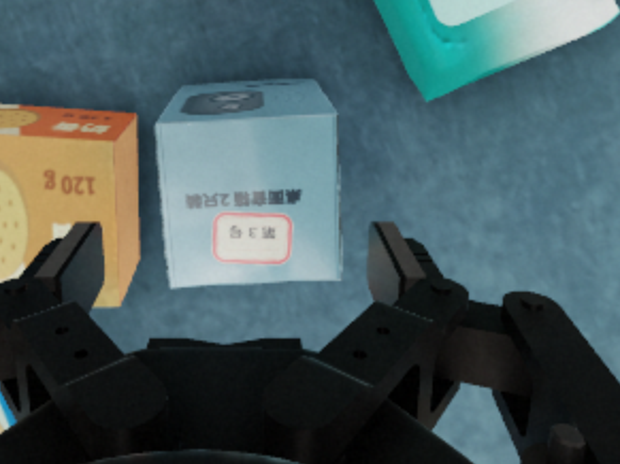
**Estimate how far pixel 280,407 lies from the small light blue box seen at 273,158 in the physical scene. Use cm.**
13.8

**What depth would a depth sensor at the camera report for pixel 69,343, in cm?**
10.4

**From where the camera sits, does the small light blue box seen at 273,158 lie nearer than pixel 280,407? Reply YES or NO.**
NO.

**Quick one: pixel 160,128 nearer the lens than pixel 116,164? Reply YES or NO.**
YES.

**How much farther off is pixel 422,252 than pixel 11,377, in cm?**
3.6

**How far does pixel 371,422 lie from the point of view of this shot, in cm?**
10.1

